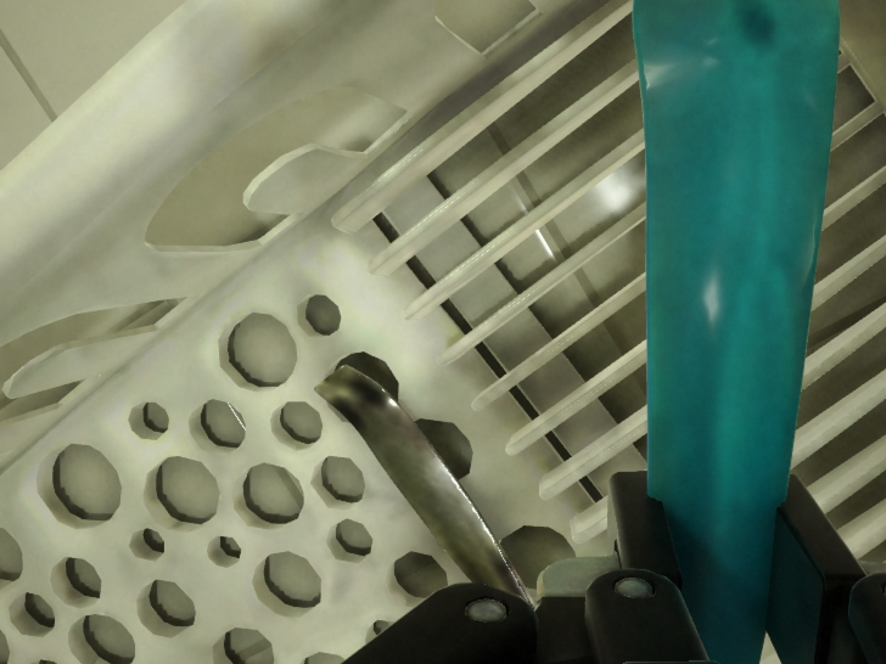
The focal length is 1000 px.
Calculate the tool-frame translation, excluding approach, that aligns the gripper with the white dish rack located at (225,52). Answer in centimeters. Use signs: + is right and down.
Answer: -8.2, -7.6
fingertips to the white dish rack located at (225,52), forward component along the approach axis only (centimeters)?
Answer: 2.2
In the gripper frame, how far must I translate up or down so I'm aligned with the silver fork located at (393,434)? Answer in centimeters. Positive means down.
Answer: 2.8
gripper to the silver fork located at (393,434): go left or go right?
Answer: left
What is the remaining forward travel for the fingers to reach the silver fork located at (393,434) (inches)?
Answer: 4.3
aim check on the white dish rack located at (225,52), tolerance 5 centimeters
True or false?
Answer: false
